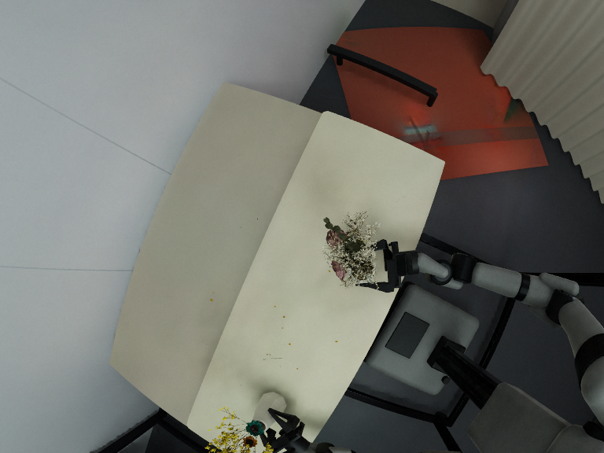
the depth at the white flower bouquet at (x=346, y=244) in cm? A rough figure will do.
39 cm
the depth at the white vase at (x=276, y=403) in cm? A rough figure will do.
60 cm
the depth at the yellow flower bouquet at (x=249, y=440) in cm? A rough figure will do.
44 cm
the depth at pixel (x=127, y=157) in cm? A rough figure will do.
64 cm
